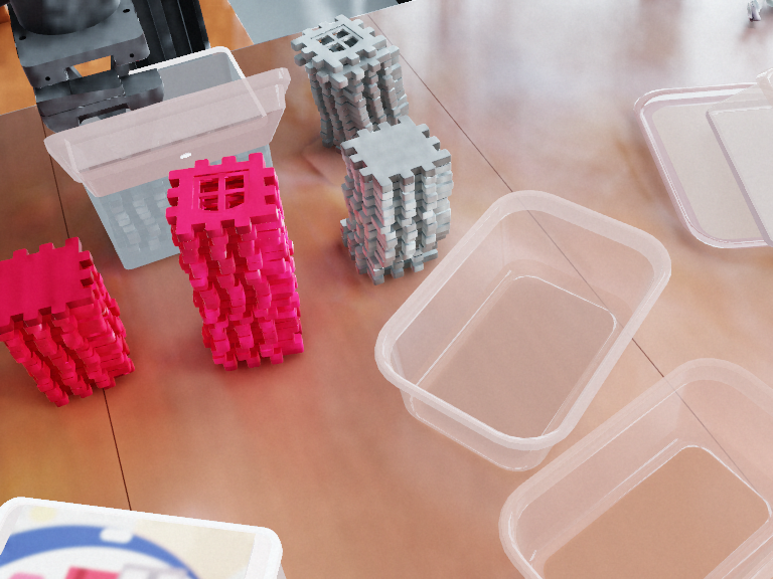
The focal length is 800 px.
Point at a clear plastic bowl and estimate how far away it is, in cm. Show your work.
Position in the image: (505, 374)
Edges: (437, 265), (608, 374)
Apparent size = sqrt((608 - 437)^2 + (374 - 265)^2) = 203 px
Physical size ≈ 11.3 cm
Distance = focal length * physical size / apparent size = 800 * 11.3 / 203 = 44.5 cm
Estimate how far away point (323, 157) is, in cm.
61.0
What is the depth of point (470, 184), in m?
0.580
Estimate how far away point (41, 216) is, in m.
0.583
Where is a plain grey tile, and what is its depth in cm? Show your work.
Position in the image: (383, 146)
Edges: (353, 168), (436, 138)
Apparent size = sqrt((436 - 353)^2 + (168 - 138)^2) = 88 px
Physical size ≈ 5.4 cm
Distance = focal length * physical size / apparent size = 800 * 5.4 / 88 = 49.1 cm
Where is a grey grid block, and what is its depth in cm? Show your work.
Position in the image: (308, 42)
Edges: (304, 58), (374, 29)
Apparent size = sqrt((374 - 304)^2 + (58 - 29)^2) = 76 px
Physical size ≈ 5.5 cm
Distance = focal length * physical size / apparent size = 800 * 5.5 / 76 = 57.9 cm
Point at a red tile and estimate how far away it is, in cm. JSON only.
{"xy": [95, 320], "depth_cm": 42.3}
